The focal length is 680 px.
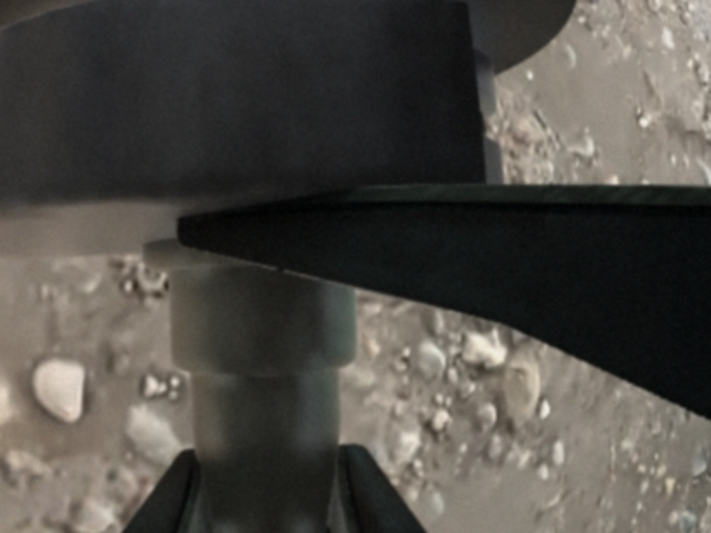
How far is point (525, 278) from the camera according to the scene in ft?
0.14

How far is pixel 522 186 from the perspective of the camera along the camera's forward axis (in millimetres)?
42

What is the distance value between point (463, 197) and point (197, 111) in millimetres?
20

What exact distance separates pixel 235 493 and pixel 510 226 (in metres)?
0.06

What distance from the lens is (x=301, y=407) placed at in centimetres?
8.7

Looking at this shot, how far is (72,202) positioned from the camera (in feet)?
0.16

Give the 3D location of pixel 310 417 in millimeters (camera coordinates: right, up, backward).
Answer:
(-6, -20, -87)

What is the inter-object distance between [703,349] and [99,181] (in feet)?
0.14

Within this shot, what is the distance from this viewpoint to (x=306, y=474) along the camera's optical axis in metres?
0.09

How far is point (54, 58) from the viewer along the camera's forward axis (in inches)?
1.95

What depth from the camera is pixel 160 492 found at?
0.266ft

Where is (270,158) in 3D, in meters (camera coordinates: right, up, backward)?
(-0.006, 0.008, -0.049)

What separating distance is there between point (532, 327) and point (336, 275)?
16mm

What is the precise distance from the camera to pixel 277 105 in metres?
0.05
